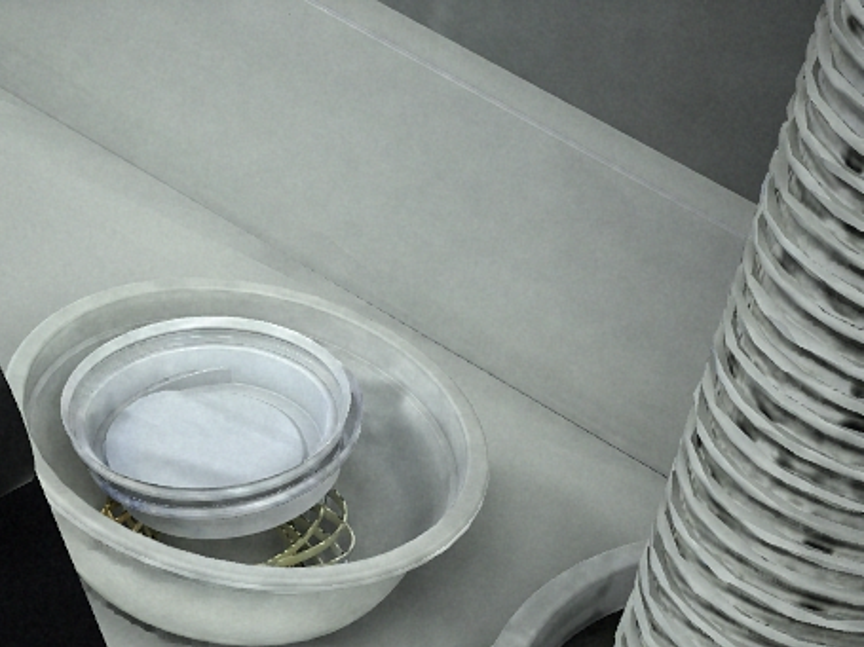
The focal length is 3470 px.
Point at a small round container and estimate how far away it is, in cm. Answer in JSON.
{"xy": [166, 439], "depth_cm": 110.6}
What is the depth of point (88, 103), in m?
1.30
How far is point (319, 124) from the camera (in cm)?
122.9
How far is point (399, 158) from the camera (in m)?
1.21
